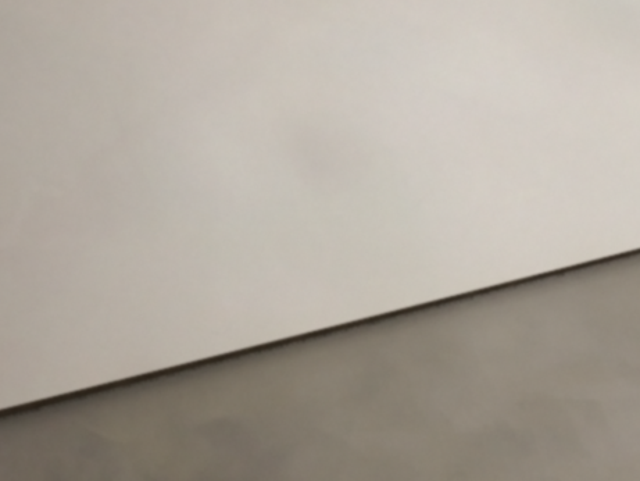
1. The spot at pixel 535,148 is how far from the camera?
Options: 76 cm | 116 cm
116 cm
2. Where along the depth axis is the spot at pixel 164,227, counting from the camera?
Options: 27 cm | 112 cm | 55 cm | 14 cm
112 cm
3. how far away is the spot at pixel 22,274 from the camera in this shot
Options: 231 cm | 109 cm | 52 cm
109 cm
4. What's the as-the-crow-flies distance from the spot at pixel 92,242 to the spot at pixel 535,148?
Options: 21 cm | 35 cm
21 cm
